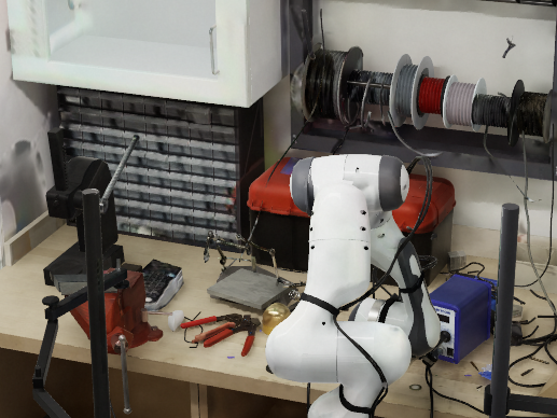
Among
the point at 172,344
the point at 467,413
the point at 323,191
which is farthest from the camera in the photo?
the point at 172,344

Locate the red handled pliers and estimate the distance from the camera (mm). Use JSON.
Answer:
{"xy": [249, 324], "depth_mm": 3788}

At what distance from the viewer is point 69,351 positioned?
12.280 ft

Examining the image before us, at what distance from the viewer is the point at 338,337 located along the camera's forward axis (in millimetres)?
2905

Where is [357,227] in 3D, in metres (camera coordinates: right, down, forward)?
(0.138, 0.033, 2.941)

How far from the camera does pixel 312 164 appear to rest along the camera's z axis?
3.065 m

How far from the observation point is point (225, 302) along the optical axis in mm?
3924

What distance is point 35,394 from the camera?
3128mm

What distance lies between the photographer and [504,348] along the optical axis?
2.732m

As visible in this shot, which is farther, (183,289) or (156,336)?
(183,289)

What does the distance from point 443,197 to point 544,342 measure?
1.527 feet

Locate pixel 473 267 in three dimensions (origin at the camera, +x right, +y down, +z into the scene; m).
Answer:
(0.475, 0.143, 4.077)

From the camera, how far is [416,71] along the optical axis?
386.7 centimetres

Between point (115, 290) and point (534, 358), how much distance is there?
36.35 inches

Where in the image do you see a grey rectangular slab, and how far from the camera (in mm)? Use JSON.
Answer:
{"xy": [234, 290], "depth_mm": 3894}

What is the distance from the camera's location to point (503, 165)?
385.9 centimetres

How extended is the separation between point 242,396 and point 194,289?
29.0cm

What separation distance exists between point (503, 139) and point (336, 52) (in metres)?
0.450

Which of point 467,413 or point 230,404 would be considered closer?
point 467,413
